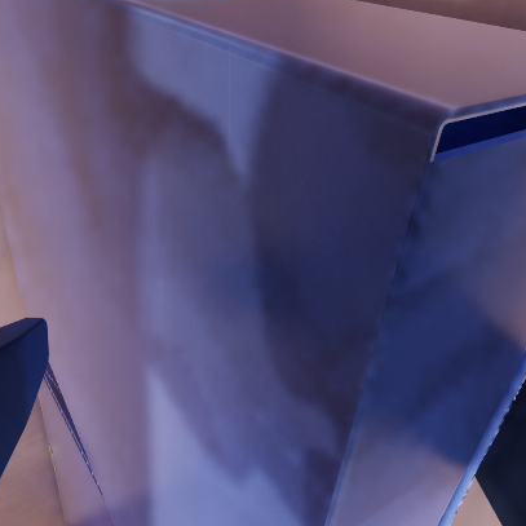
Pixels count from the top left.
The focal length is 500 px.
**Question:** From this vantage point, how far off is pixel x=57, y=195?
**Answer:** 0.164 meters

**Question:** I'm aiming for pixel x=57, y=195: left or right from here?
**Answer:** left

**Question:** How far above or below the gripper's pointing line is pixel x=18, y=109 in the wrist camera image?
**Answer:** 0.046 meters up

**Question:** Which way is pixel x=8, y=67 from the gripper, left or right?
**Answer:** left

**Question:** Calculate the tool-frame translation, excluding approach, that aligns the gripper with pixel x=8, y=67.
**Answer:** 0.081 meters left, then 0.061 meters up

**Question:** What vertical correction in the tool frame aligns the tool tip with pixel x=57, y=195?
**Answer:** 0.020 meters up

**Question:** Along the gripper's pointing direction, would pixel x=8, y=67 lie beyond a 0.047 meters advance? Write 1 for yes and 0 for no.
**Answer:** 1

